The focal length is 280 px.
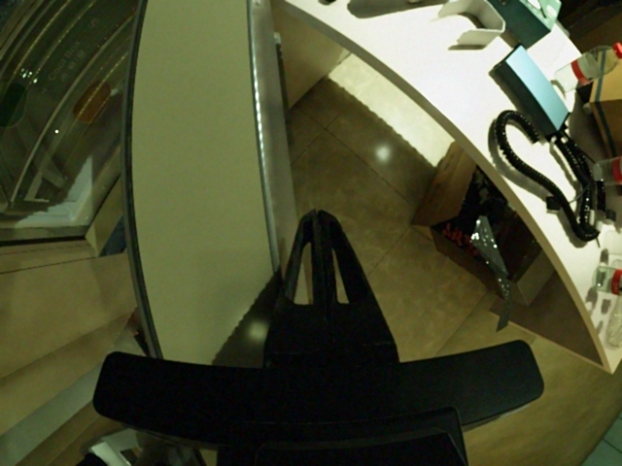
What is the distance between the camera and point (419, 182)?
1.257m

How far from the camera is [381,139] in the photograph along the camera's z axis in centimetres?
124.7

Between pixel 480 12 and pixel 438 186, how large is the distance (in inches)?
32.67

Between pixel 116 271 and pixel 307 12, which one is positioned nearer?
pixel 307 12

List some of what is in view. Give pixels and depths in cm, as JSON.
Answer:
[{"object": "open carton", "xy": [441, 201], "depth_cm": 103.9}, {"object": "water bottle", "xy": [571, 72], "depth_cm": 34.7}]

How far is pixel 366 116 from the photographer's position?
4.075ft

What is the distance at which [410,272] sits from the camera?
126.9 centimetres

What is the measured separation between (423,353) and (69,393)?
184.9 centimetres

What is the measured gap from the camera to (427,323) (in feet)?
4.197

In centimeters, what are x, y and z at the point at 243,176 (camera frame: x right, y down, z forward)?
(-2.5, -2.1, 9.8)

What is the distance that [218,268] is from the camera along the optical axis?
0.099 metres

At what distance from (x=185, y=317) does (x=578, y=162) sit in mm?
738

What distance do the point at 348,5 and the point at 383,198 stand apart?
0.936 meters

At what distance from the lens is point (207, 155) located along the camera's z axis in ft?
0.319

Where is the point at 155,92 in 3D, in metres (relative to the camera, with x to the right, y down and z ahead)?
(-0.066, -0.060, 0.096)

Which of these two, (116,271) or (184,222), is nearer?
(184,222)

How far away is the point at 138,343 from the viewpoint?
1.201 metres

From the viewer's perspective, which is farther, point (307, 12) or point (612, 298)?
point (612, 298)
